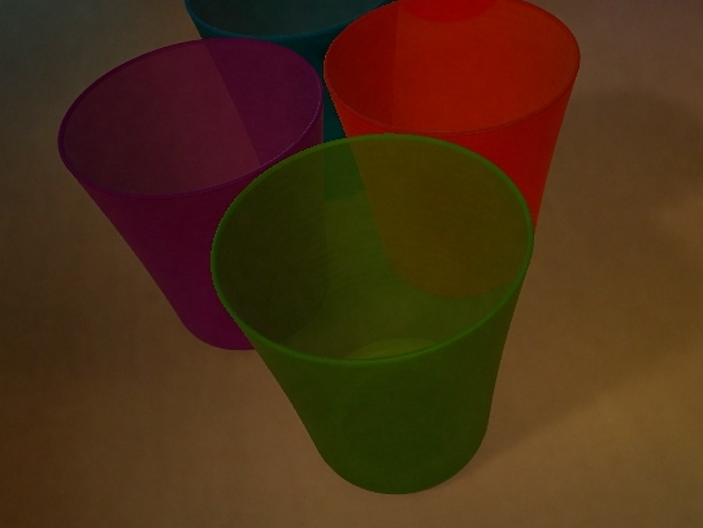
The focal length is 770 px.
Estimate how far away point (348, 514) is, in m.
0.220
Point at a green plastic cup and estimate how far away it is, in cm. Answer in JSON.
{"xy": [381, 312], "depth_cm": 24.4}
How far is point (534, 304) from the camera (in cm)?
26.5
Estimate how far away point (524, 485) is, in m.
0.221
